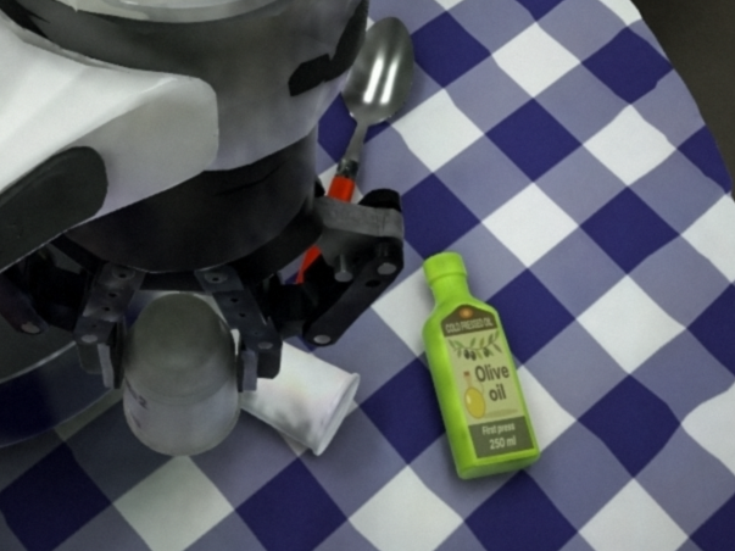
### What's the depth to pixel (112, 326) in m? Roughly is fine.
I'd say 0.35 m.

### Work out how far pixel (100, 277) is from the camera's viewpoint. (in m) Roughly is fine.
0.31 m.

### Which is more close to camera, the capped shaker at (163, 376) or the red-handled spoon at (389, 59)?
The capped shaker, it seems.

### What depth would a depth sensor at the camera report for the green bottle at (475, 388) in m? Roughly is fine.
0.57 m or so.

